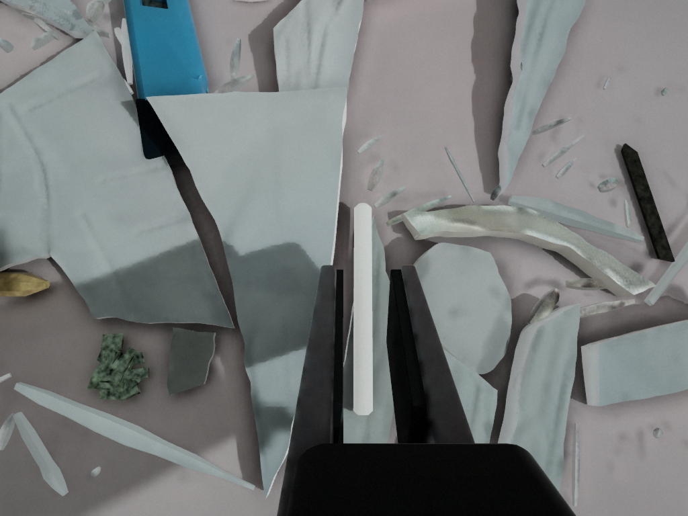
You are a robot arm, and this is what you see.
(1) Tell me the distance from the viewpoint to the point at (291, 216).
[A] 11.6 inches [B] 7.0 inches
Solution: [B]
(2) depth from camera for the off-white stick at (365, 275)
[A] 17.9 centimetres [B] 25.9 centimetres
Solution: [A]
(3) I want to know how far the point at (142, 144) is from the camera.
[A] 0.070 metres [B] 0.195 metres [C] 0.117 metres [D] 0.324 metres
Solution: [B]
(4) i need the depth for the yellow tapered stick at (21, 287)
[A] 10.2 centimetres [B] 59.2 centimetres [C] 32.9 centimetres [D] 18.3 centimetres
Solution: [D]
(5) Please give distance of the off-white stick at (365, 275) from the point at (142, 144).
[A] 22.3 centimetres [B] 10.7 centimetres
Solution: [B]
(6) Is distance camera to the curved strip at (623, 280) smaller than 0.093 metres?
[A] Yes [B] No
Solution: [B]
